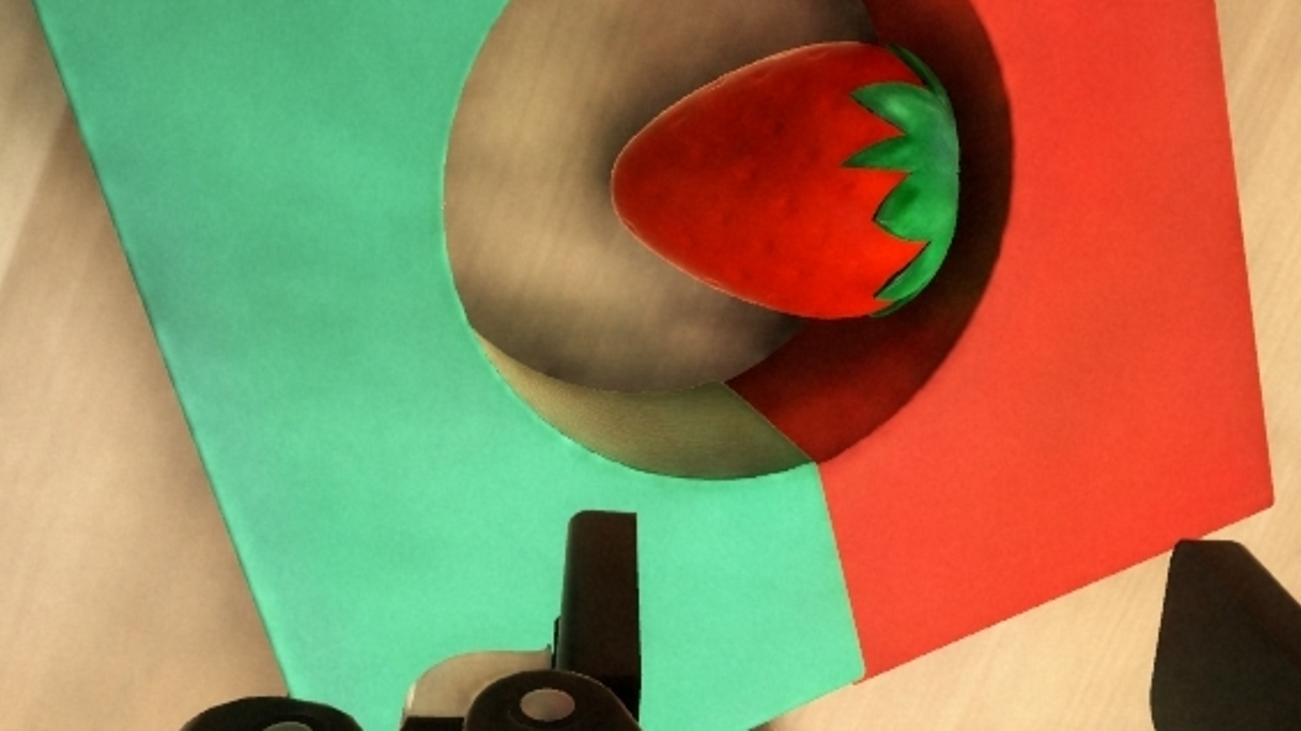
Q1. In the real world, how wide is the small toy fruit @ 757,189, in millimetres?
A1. Measured across, the small toy fruit @ 757,189 comes to 47 mm.

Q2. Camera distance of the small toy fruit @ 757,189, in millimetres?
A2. Looking through the camera, the small toy fruit @ 757,189 is about 202 mm away.

